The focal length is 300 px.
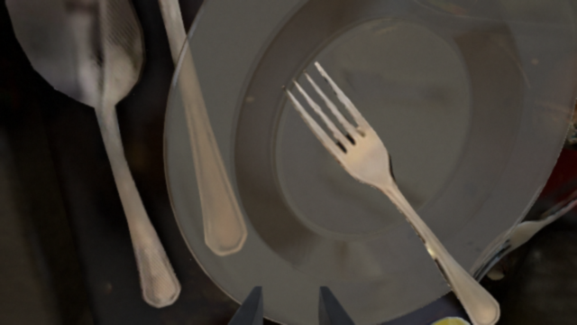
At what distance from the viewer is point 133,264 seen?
145 mm

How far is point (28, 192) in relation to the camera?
0.353 ft

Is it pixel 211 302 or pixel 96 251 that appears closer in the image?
pixel 96 251

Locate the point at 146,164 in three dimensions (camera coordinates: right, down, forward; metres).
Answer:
(-0.063, 0.001, 0.130)

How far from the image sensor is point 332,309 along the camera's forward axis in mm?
92

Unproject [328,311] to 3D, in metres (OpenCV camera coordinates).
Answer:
(0.012, 0.046, 0.090)

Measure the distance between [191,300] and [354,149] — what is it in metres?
0.120

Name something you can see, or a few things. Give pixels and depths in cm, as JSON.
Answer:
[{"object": "spoon", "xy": [63, 51], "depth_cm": 10.5}, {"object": "steel fork", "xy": [376, 170], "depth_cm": 15.3}]

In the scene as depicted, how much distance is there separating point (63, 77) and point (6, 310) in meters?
0.093

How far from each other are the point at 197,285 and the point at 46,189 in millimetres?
85

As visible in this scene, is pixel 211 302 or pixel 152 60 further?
pixel 211 302

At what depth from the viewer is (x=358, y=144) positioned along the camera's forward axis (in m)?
0.150

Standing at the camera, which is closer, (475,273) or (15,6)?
(15,6)

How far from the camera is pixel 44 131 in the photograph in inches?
4.51

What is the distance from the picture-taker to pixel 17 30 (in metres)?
0.096

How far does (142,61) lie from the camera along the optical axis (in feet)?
0.361

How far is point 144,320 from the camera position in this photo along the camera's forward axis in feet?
0.517

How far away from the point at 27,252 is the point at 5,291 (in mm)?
19
